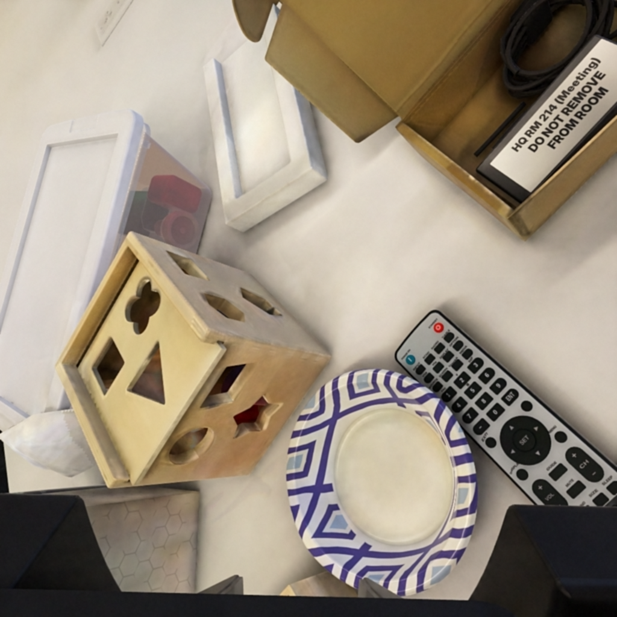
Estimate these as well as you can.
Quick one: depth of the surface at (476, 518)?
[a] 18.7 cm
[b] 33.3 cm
b
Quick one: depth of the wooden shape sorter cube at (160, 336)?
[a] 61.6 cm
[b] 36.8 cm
b
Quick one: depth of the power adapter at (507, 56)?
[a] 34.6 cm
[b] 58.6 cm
a
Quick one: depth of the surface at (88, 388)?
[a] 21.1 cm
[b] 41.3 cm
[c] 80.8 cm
b
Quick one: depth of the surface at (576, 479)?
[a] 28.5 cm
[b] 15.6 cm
a
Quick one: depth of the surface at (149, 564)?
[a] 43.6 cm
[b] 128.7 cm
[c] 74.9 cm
a
